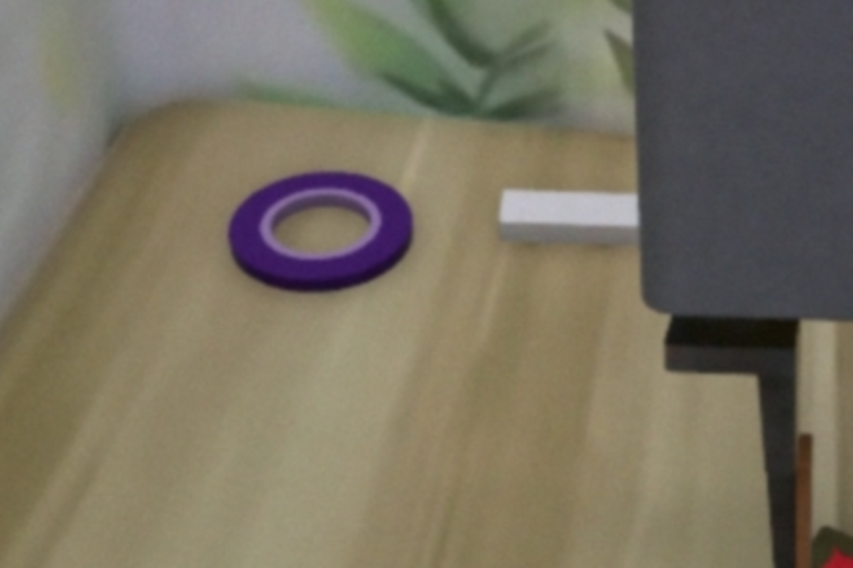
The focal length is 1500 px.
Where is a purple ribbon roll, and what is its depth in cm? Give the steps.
Location: (252, 247)
Edge pixels: (228, 232), (414, 232)
Apparent size = 414 - 228 = 186 px
Real size ≈ 7.1 cm
Depth = focal length × real size / apparent size = 1500 × 7.1 / 186 = 57.3 cm
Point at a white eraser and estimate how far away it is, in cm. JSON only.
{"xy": [535, 208], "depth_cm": 57.5}
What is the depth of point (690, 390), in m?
0.509
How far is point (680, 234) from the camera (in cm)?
29.1
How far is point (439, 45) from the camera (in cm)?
67.1
